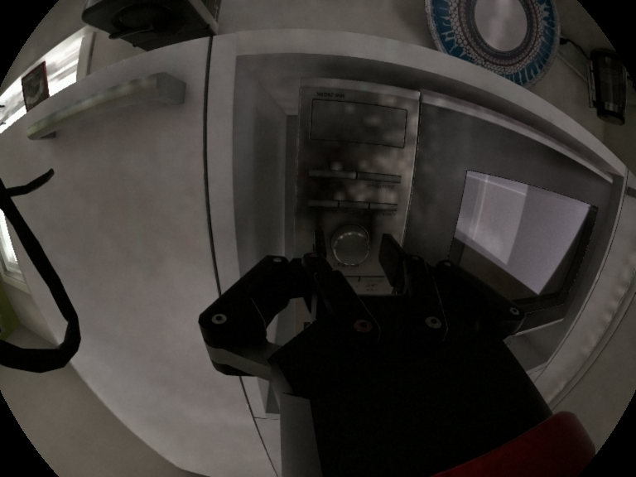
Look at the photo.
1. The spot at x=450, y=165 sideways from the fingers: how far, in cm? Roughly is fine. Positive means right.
8
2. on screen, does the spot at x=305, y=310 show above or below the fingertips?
below
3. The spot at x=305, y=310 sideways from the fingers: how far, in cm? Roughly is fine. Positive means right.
-4
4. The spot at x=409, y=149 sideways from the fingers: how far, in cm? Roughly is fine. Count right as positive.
4
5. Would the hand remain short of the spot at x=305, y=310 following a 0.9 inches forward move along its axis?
nope
